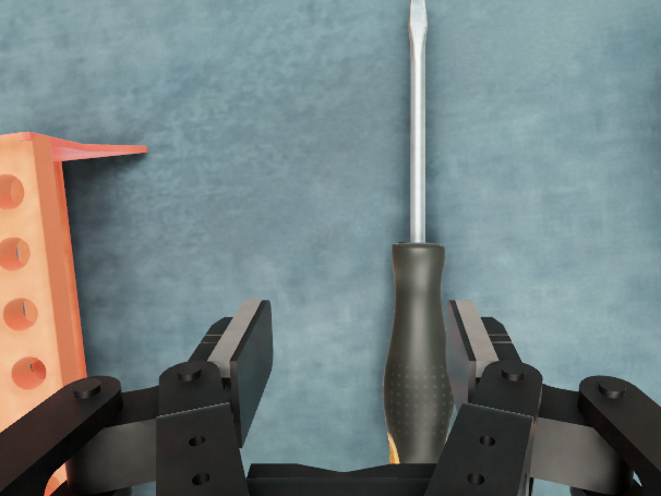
Input: How far do I need to slide sideways to line up with the orange holder located at column 34, row 214? Use millimeters.
Output: 107 mm to the left or so.
Input: Using the camera on my hand, how far up or down is the black handled screwdriver located at column 411, row 396 from where I point? Use millimeters.
Output: The black handled screwdriver located at column 411, row 396 is 51 mm down.
Input: Move the end effector until it points at point column 393, row 190 — how far in each direction, sideways and vertical? Use millimeters.
Output: Just 12 mm to the right and 21 mm up.
Input: Give the lateral move that would center the gripper on the black handled screwdriver located at column 411, row 396. Use millimeters.
Output: Something like 18 mm to the right.
Input: Tell me the sideways offset of point column 63, row 51 relative to the end effector. Use millimeters.
Output: About 129 mm to the left.
Input: Would a move to the left bring the gripper in line with point column 327, row 369? (Y/N)
Output: Y
Input: I need the approach-axis distance from the fingertips to the black handled screwdriver located at column 411, row 396. Use millimeters.
Output: 50 mm forward.
